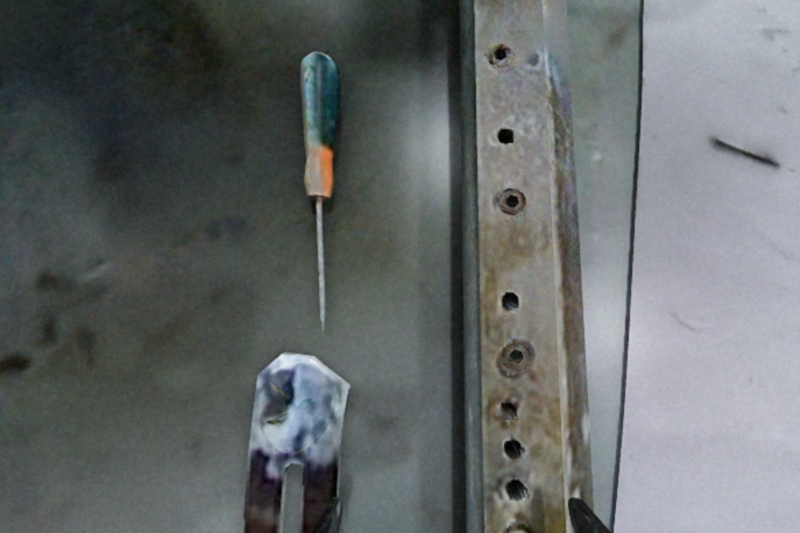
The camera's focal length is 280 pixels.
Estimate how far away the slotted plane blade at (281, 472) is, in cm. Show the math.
True span ≈ 4.3 cm
Endpoints: (247, 469), (338, 479)
Span in the image = √((338 - 247)² + (479 - 469)²) = 92 px
Distance = focal length · true span / span in the image = 280 · 4.3 / 92 = 13.1 cm
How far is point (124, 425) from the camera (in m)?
0.14
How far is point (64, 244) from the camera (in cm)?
14.7
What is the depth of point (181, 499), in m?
0.14
